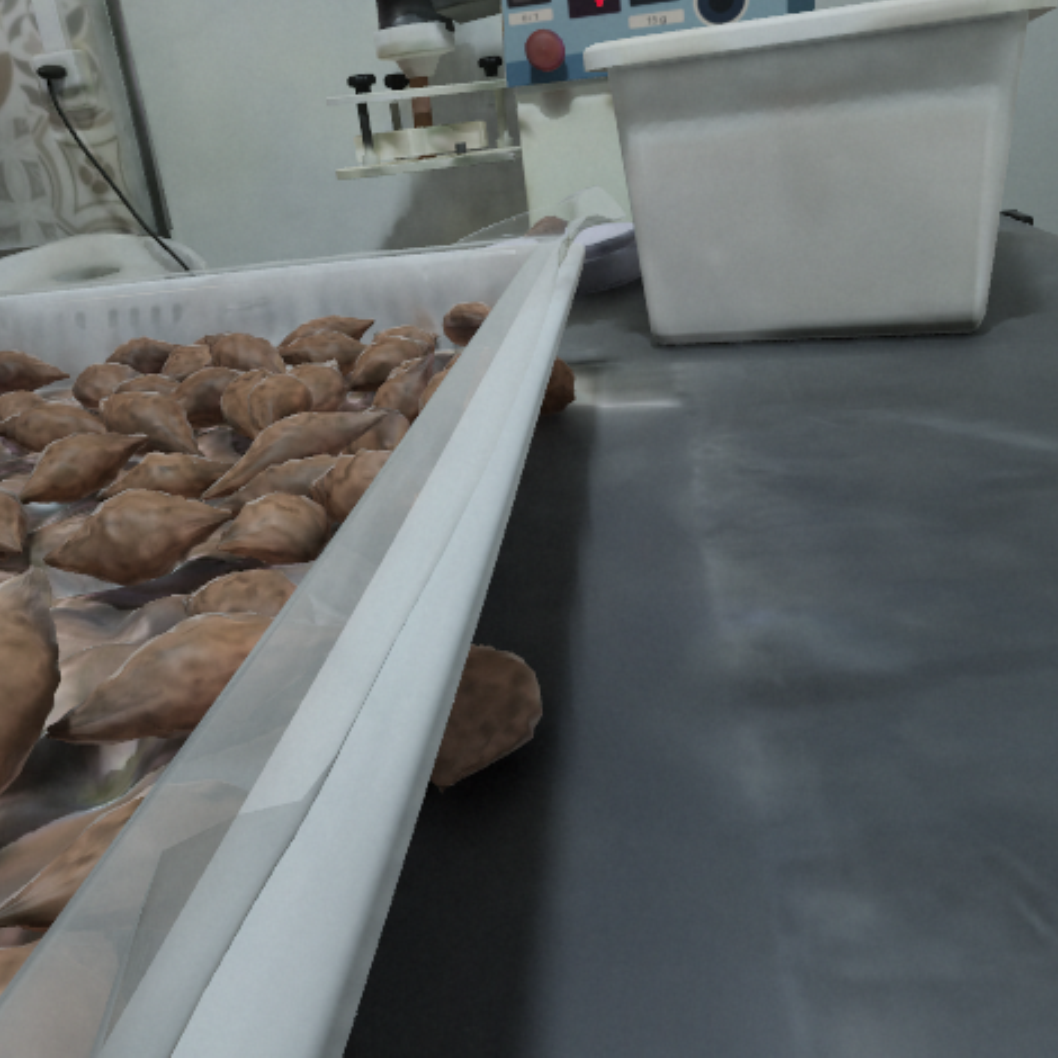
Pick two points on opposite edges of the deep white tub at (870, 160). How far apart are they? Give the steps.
True size ≈ 15.9 cm
Opposite edges: (819, 10), (867, 335)
Size in the image = √((867 - 819)² + (335 - 10)²) = 329 px
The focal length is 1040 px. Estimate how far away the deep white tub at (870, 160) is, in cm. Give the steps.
Distance = focal length × true size / size in the image = 1040 × 15.9 / 329 = 50.3 cm
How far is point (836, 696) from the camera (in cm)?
23.3
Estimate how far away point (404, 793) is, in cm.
10.0
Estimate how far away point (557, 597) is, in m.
0.30
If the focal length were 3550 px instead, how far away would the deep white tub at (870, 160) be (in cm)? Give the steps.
Distance = focal length × true size / size in the image = 3550 × 15.9 / 329 = 171.6 cm
